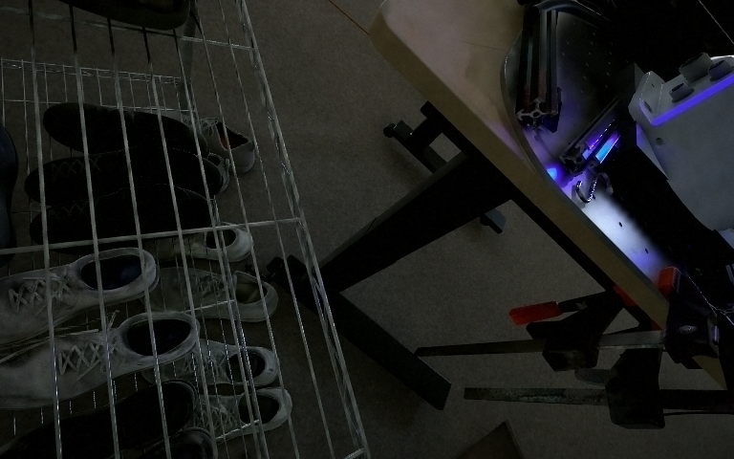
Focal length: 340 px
Comparing the spot at pixel column 376, row 189 and the spot at pixel column 56, row 291, the smaller distance from the camera belongs to the spot at pixel column 56, row 291.
Of the wire shoe rack near column 189, row 30 and the spot at pixel column 555, row 66, the more distant from the viewpoint is the wire shoe rack near column 189, row 30.
The distance between the camera and the spot at pixel column 506, row 171 comes out to 31.1 cm.
Looking at the spot at pixel column 435, row 267 and the spot at pixel column 261, row 235, the camera sits closer to the spot at pixel column 261, row 235.
The distance between the lens and the spot at pixel column 334, row 163 is 119.1 cm.
